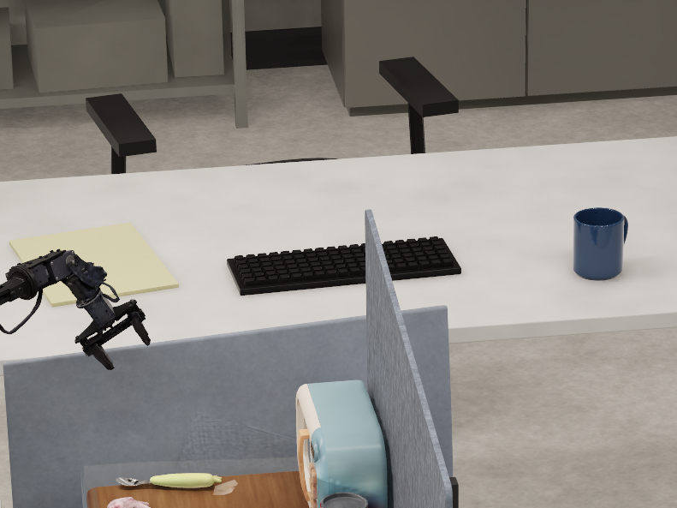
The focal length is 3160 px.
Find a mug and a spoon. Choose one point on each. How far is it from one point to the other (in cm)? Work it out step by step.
Mug: at (601, 249), depth ≈ 500.3 cm
Spoon: at (182, 478), depth ≈ 447.7 cm
Difference across the image ≈ 74.3 cm
Depth difference = 500.3 - 447.7 = 52.6 cm
Straight-line distance = sqrt(difference across the image^2 + depth difference^2) = sqrt(74.3^2 + 52.6^2) = 91.0 cm
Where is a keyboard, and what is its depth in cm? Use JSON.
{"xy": [251, 270], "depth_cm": 507.8}
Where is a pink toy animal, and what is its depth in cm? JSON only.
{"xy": [121, 506], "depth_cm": 438.9}
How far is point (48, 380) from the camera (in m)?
4.502
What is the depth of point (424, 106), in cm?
585.8
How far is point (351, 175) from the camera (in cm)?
547.8
